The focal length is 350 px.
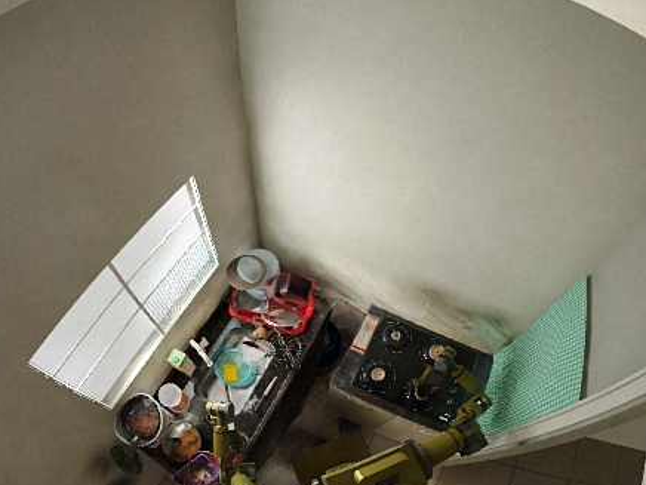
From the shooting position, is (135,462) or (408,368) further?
(408,368)

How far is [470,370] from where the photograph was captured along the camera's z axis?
5.970 ft

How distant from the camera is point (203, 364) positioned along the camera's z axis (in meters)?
1.752

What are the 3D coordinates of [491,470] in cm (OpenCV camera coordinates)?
(130.6, 180.9, 216.4)

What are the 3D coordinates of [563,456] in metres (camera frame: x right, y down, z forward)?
(2.045, 1.875, 2.163)

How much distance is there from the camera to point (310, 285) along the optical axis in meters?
1.879

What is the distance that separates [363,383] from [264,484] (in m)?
1.210

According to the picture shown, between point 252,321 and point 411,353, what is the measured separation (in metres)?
0.889

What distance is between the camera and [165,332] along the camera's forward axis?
1.520 m

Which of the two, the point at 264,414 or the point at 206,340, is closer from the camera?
the point at 264,414

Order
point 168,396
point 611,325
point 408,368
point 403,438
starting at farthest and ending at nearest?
point 403,438
point 408,368
point 168,396
point 611,325

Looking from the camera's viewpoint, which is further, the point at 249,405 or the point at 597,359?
the point at 249,405

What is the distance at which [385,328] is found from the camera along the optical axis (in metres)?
1.962

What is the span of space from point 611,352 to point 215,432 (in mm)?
1466

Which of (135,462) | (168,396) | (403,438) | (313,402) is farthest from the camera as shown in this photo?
(313,402)

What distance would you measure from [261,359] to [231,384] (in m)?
0.218

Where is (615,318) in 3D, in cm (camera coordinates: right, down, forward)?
(97.5, 27.8, 88.6)

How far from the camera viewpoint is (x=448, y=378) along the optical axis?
179.0 cm

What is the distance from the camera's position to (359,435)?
2.123 meters

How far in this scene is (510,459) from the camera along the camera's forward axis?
7.245 feet

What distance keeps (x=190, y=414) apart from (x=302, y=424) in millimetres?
1081

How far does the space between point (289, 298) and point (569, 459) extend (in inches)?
110.84

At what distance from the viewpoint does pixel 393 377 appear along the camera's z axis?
5.890 feet
